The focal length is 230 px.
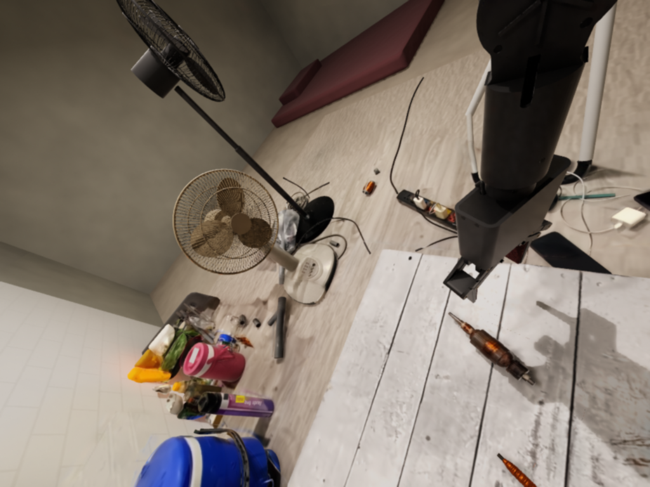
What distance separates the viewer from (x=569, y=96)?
0.437ft

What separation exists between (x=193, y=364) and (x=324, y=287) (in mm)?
661

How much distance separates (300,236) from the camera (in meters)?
1.419

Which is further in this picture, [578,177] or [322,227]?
[322,227]

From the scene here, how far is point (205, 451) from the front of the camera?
61.2 cm

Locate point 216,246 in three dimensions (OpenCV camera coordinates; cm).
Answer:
(-40.8, 1.3, 84.4)

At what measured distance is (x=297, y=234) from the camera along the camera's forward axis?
57.10 inches

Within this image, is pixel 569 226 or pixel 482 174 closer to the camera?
pixel 482 174

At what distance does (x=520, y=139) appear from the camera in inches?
6.08

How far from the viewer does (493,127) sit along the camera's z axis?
0.524 ft

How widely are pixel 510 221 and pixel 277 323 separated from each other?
40.56 inches

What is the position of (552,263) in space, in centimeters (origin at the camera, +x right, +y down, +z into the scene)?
(64.1, 5.6, 63.3)

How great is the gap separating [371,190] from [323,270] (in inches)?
20.84

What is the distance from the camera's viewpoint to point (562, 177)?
0.207m

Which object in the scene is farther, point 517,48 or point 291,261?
point 291,261

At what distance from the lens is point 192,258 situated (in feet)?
2.622

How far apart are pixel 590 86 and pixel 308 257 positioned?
112.6 centimetres
